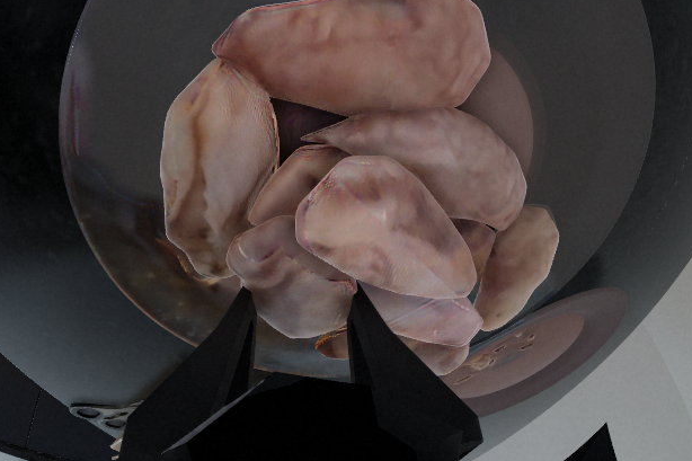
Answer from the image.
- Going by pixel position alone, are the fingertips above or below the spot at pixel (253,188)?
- In the image, the fingertips are below the spot at pixel (253,188).
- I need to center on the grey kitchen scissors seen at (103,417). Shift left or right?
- The answer is left.
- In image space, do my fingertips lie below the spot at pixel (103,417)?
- No.
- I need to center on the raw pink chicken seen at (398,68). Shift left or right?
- The answer is right.
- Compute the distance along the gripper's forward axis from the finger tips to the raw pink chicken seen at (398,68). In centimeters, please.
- I'd say 0.8 centimeters.
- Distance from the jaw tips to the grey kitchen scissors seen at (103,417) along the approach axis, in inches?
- Around 0.3 inches to go.
